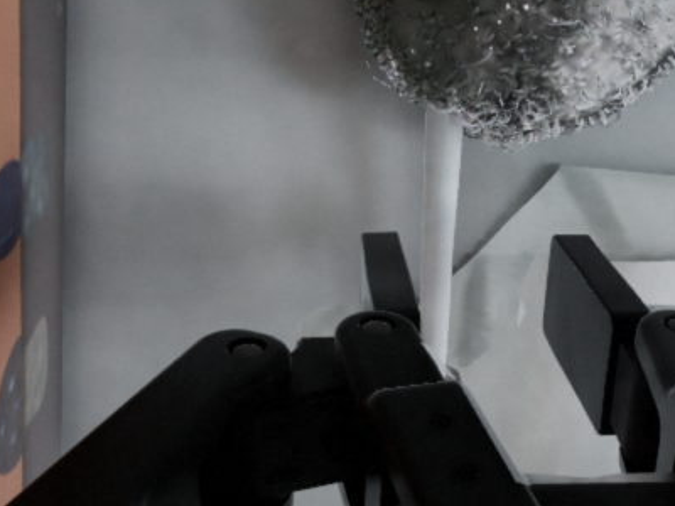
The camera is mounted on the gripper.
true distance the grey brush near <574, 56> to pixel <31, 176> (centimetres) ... 11
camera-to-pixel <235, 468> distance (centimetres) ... 12
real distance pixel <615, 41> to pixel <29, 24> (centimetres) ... 11
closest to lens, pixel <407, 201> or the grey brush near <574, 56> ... grey brush near <574, 56>
